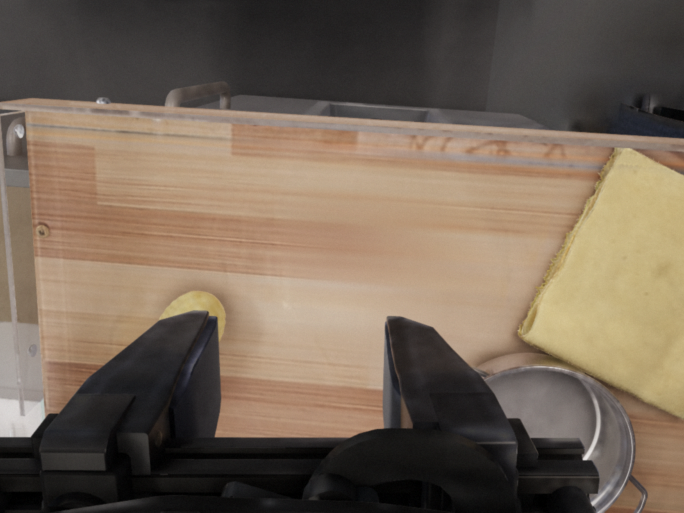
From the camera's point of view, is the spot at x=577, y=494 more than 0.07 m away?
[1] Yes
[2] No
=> 1
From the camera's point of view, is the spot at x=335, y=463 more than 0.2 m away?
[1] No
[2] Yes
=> 1
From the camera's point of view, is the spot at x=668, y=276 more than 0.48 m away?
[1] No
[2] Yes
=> 1
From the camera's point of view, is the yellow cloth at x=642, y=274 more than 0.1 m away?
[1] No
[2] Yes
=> 2
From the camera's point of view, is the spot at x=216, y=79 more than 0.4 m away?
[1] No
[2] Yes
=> 2
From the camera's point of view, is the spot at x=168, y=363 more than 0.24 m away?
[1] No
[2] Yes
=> 1
